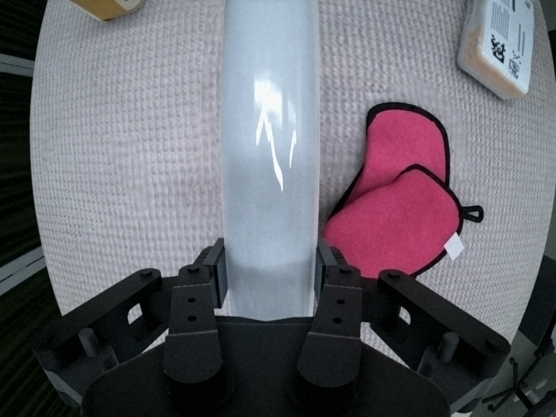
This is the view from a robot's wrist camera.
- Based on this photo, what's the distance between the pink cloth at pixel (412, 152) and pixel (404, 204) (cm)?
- Around 5 cm, point to point.
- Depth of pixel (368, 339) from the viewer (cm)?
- Approximately 28 cm.
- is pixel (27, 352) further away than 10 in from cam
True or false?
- true
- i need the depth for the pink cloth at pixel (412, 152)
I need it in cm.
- Somewhere near 22 cm.
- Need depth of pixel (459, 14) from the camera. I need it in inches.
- The depth is 8 in.
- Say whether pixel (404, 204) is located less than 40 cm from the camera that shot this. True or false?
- true
